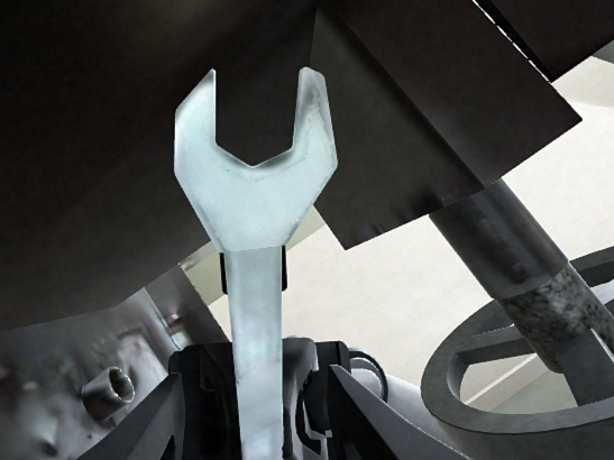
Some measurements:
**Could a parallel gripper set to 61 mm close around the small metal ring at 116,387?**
yes

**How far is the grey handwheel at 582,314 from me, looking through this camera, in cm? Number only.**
15.2

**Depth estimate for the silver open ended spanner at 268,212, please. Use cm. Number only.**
10.5

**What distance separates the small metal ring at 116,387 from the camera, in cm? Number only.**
26.6

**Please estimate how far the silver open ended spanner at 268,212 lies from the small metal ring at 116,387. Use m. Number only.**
0.221

